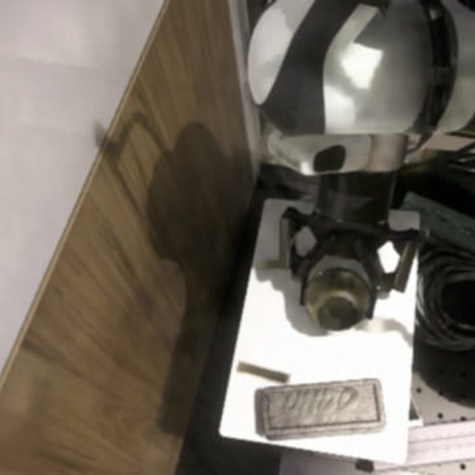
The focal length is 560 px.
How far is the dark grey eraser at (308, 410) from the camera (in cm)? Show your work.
Actual size: about 12.6 cm
Endpoints: (262, 414), (383, 404)
Size in the image = sqrt((383 - 262)^2 + (414 - 404)^2) = 121 px
Distance = focal length * actual size / size in the image = 560 * 12.6 / 121 = 58.3 cm
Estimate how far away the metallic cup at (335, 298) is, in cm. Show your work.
Actual size: about 7.2 cm
Endpoints: (314, 276), (360, 323)
Size in the image = sqrt((360 - 314)^2 + (323 - 276)^2) = 66 px
Distance = focal length * actual size / size in the image = 560 * 7.2 / 66 = 61.1 cm
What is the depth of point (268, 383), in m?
0.62
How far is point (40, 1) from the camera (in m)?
0.50
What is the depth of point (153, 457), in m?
1.12
